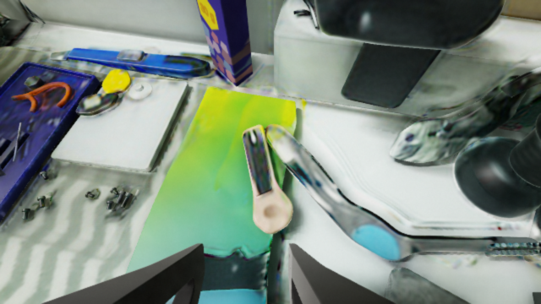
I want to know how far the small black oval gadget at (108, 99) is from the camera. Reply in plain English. 19.0 cm or so.
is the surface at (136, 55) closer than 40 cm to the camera yes
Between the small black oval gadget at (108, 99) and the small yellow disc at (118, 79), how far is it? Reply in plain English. The distance is about 2.1 cm.
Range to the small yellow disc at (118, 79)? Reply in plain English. Approximately 20.2 cm.
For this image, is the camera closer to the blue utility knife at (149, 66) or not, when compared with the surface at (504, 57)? no
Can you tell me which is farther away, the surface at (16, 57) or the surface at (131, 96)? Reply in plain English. My answer is the surface at (16, 57).
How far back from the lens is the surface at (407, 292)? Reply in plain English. 13.3 cm.
